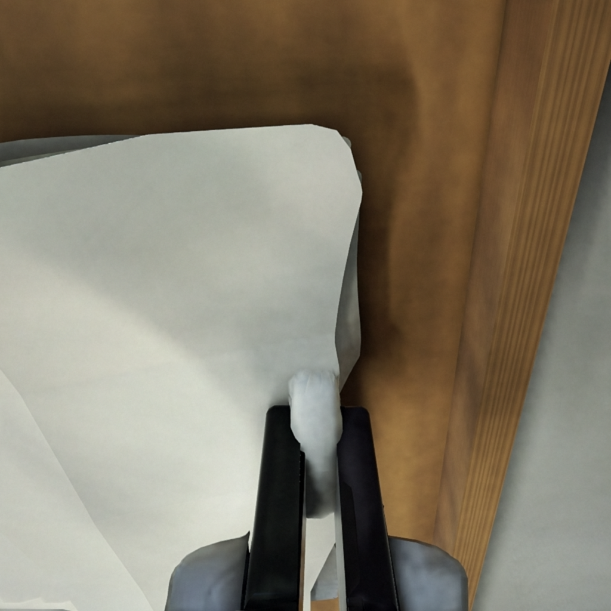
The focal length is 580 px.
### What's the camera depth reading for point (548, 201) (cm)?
8.0 cm

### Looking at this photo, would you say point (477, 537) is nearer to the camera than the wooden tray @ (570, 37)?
nope

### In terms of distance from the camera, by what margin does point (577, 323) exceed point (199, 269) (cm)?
4.3 cm

